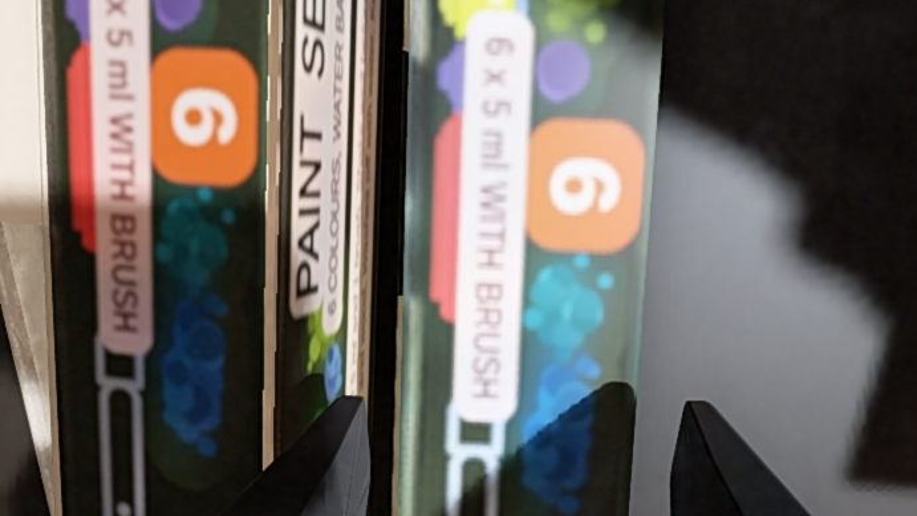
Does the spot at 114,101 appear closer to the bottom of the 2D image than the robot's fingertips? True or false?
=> False.
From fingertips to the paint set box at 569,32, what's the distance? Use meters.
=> Around 0.053 m, I'd say.
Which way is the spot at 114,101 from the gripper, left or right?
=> Left, no doubt.
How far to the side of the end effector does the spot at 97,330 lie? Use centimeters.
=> Something like 6.0 cm to the left.
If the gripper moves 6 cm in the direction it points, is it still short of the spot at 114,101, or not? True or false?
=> false
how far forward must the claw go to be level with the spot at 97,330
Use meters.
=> Close to 0.017 m.
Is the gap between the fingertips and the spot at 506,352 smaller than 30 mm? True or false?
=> true
